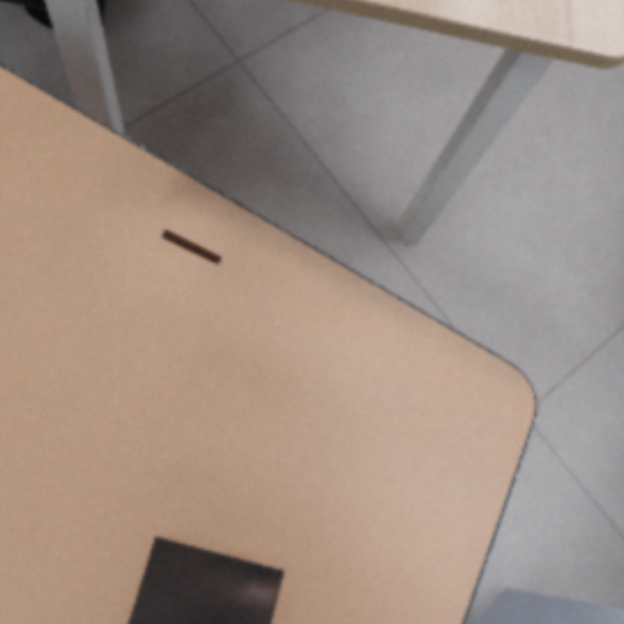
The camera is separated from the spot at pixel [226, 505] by 22.6 inches.
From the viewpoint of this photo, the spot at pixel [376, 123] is 59.3 inches away.
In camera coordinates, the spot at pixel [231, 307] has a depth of 24.1 inches.
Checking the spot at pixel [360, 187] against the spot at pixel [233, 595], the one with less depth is the spot at pixel [233, 595].
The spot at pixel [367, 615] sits 22.4 inches from the camera.
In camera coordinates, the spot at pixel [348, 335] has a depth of 24.4 inches.
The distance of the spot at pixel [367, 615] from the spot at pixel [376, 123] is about 42.9 inches.
